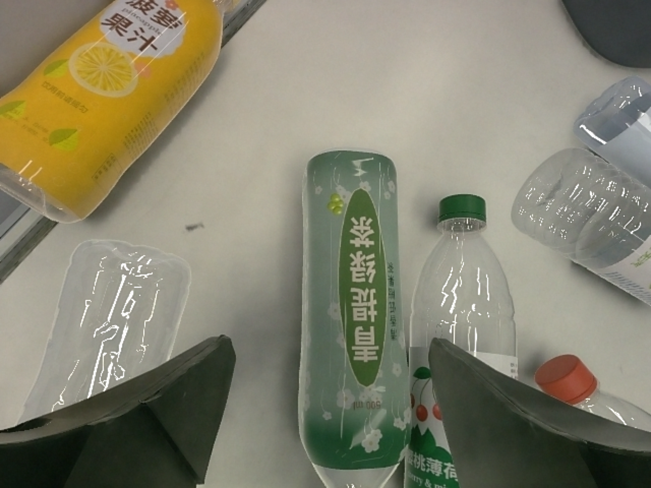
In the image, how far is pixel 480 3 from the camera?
1.187 ft

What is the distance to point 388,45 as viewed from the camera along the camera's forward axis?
0.331 meters

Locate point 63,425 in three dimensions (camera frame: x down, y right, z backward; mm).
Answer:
(34, -49, -71)

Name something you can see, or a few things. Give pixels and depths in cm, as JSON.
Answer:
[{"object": "clear plastic bottle", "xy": [583, 193], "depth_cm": 24.3}, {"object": "green plastic bottle", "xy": [337, 401], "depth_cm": 19.4}]

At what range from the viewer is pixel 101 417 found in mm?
77

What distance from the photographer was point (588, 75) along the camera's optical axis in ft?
1.187

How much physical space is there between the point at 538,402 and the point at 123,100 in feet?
0.782

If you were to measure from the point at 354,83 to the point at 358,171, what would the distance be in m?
0.126

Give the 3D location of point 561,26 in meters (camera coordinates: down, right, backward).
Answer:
(-0.213, 0.232, -0.372)

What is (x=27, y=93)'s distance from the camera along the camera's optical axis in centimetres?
19.9

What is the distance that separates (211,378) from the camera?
124 millimetres

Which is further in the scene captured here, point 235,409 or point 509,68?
point 509,68

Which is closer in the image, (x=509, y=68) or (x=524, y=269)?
(x=524, y=269)

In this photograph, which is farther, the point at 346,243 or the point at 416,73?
the point at 416,73

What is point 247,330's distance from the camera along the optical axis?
251mm

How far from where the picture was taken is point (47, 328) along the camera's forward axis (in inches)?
9.12

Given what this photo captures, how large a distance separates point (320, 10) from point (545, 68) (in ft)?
0.705

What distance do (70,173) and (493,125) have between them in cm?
31.5
